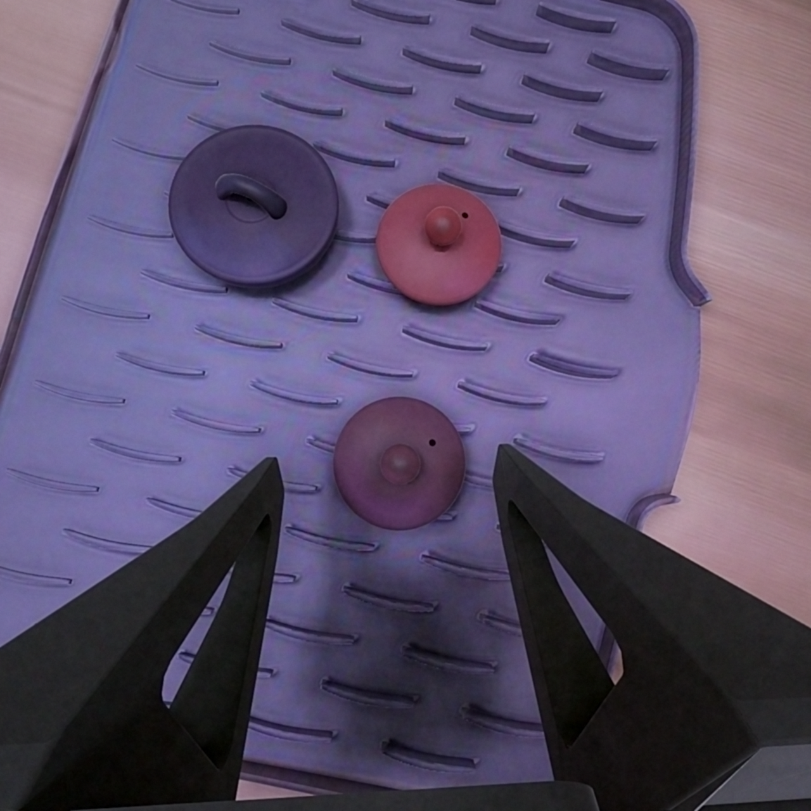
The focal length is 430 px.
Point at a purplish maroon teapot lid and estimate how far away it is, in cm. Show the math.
Position in the image: (417, 455)
Edge pixels: (399, 396), (399, 530)
Size in the image = 530 − 396 = 134 px
True size ≈ 4.5 cm
Distance = focal length × true size ÷ size in the image = 430 × 4.5 ÷ 134 = 14.4 cm
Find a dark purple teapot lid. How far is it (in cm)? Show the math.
Position in the image: (227, 211)
Edge pixels: (168, 206), (339, 206)
Size in the image = 339 − 168 = 171 px
True size ≈ 5.9 cm
Distance = focal length × true size ÷ size in the image = 430 × 5.9 ÷ 171 = 14.8 cm
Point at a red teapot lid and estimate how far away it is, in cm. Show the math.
Position in the image: (419, 239)
Edge pixels: (375, 244), (501, 244)
Size in the image = 501 − 375 = 126 px
True size ≈ 4.5 cm
Distance = focal length × true size ÷ size in the image = 430 × 4.5 ÷ 126 = 15.4 cm
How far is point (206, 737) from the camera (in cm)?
8.3
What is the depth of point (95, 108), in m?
0.165
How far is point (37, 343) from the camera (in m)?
0.155
